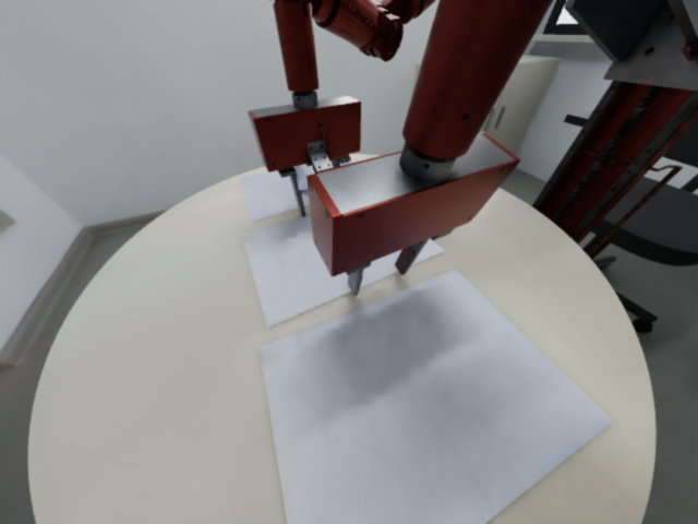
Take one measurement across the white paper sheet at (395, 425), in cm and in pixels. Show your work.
Real span ≈ 29.1 cm
Edge pixels: (279, 472), (552, 363)
Span in the image = √((552 - 279)² + (472 - 363)²) = 294 px
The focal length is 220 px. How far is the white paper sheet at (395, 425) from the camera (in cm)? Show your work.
Depth = focal length × real span / span in the image = 220 × 29.1 / 294 = 21.8 cm
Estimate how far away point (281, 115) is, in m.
0.305
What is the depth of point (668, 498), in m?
0.630
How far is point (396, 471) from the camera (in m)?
0.186
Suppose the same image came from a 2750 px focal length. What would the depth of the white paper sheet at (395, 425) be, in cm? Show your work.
Depth = focal length × real span / span in the image = 2750 × 29.1 / 294 = 272.2 cm
